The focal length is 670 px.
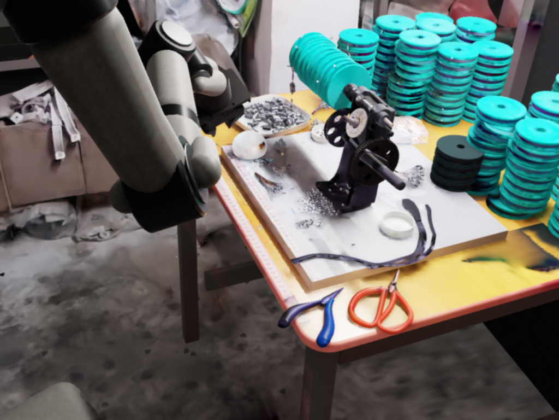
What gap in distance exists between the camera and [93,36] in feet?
1.727

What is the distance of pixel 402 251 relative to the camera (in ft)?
3.240

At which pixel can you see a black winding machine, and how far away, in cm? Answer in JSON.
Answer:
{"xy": [367, 162], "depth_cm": 95.7}

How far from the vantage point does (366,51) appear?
4.267 ft

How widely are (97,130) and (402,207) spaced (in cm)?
61.3

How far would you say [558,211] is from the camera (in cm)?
105.4

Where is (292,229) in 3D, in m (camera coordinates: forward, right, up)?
(1.018, 0.019, -0.030)

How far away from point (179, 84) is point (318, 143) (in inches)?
18.29

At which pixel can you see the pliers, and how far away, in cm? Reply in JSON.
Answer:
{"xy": [287, 318], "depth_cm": 87.5}

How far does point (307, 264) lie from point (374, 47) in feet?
1.793

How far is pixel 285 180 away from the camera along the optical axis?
44.37 inches

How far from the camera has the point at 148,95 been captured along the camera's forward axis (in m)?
0.588

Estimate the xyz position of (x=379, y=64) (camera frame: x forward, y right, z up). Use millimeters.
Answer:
(1366, 202, 295)

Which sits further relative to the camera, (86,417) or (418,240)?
(86,417)

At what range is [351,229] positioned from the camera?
3.365 feet

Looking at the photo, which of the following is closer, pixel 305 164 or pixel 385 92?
pixel 305 164

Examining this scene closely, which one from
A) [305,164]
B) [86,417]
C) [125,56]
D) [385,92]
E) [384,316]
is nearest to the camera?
[125,56]

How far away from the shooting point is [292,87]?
3.825 feet

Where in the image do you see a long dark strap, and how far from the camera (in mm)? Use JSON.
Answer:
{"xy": [422, 233], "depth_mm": 1017}

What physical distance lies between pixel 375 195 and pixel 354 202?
3.6 cm
